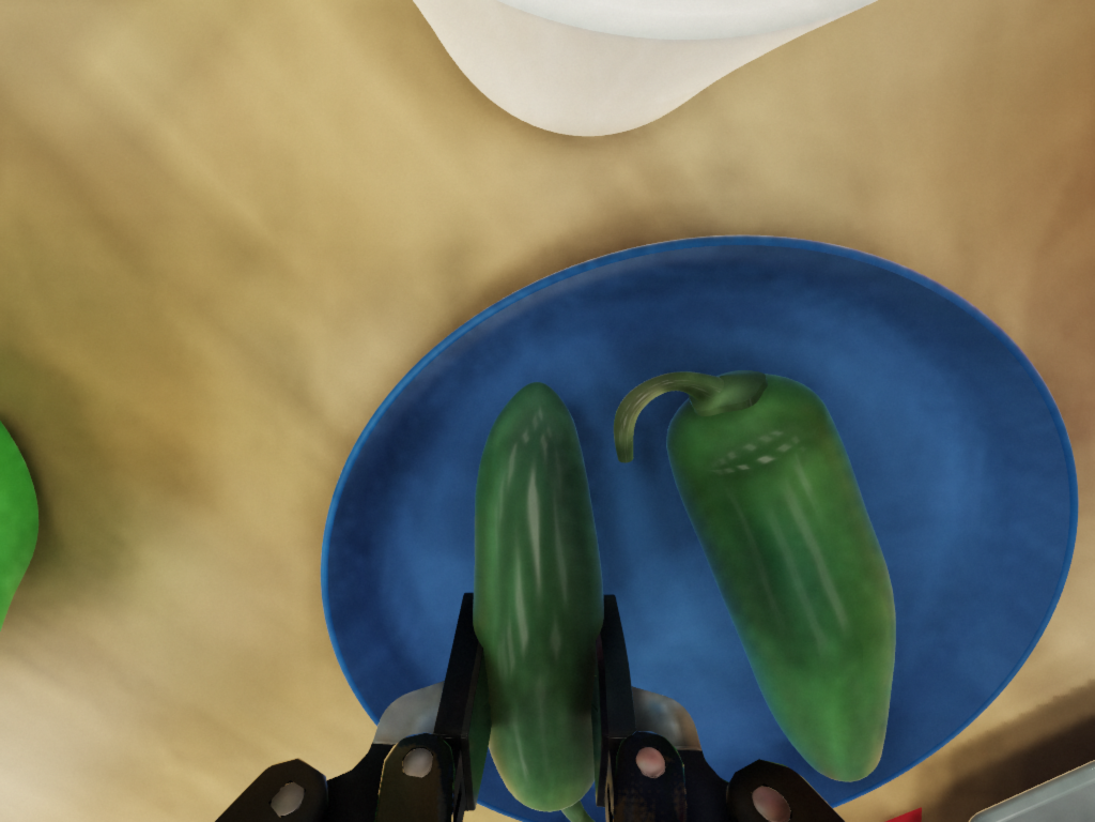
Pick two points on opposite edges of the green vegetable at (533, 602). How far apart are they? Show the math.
Physical size ~ 2.9 cm
Edges: (473, 602), (604, 602)
Size in pixels = 604 - 473 = 131 px
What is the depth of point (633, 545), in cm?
14.3
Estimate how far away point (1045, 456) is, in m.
0.116
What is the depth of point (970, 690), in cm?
14.4
